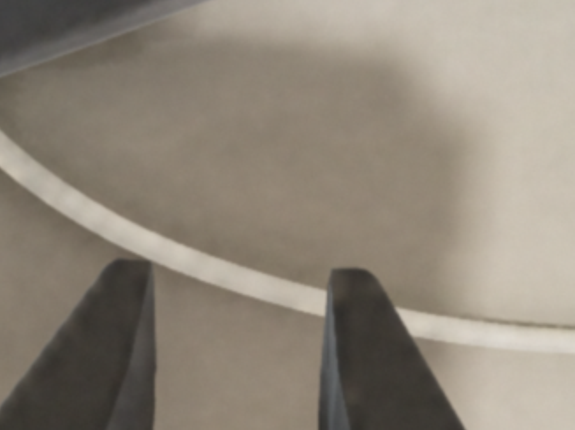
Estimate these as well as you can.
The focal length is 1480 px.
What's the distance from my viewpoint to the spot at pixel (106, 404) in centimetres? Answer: 8.4 centimeters
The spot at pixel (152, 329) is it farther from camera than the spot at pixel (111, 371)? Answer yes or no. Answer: yes
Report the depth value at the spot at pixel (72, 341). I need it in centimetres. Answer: 9.2 centimeters
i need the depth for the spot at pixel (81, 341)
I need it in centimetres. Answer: 9.2 centimeters
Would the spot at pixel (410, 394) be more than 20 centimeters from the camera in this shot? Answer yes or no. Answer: no
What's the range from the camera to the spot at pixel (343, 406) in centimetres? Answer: 8.7 centimeters
